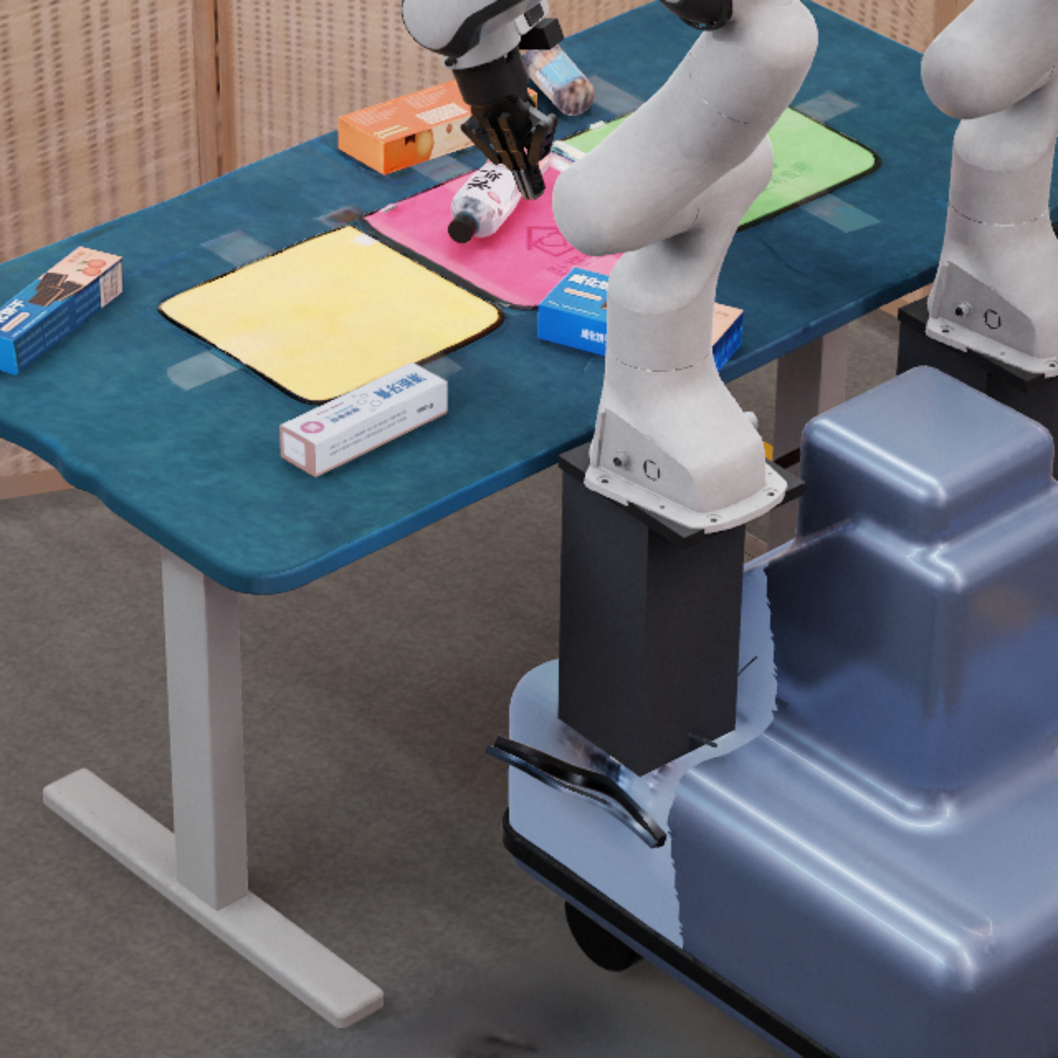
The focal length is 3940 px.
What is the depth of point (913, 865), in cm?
420.1
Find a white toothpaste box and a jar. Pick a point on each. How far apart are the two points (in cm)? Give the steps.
White toothpaste box: pixel (328, 448), depth ≈ 416.3 cm
Jar: pixel (543, 65), depth ≈ 488.1 cm
Offset in the image plane ≈ 54.0 cm
Depth offset = 488.1 - 416.3 = 71.8 cm
Straight-line distance = sqrt(offset in the image plane^2 + depth offset^2) = sqrt(54.0^2 + 71.8^2) = 89.8 cm
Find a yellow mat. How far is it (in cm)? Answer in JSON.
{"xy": [371, 298], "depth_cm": 447.9}
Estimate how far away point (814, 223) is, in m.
4.643
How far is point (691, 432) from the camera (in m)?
4.078
